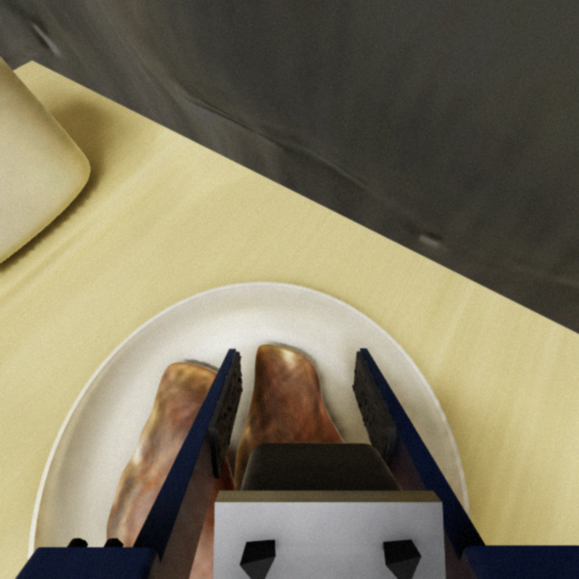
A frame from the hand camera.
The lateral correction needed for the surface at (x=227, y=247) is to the left.
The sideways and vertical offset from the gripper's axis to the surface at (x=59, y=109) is 27.1 centimeters to the left and 18.7 centimeters up.
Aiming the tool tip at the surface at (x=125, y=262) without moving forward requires 14.3 centimeters to the left and 3.8 centimeters up.
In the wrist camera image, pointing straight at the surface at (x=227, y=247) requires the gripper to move up.
